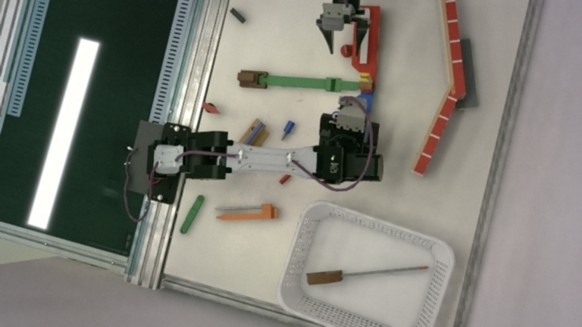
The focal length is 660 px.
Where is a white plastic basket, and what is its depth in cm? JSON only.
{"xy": [341, 235], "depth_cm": 156.4}
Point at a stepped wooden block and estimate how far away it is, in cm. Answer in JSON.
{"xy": [256, 141], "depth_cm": 161.5}
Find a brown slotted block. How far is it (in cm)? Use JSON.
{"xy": [244, 77], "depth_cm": 159.1}
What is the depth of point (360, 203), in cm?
156.8
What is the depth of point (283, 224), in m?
1.598
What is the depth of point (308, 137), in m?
1.600
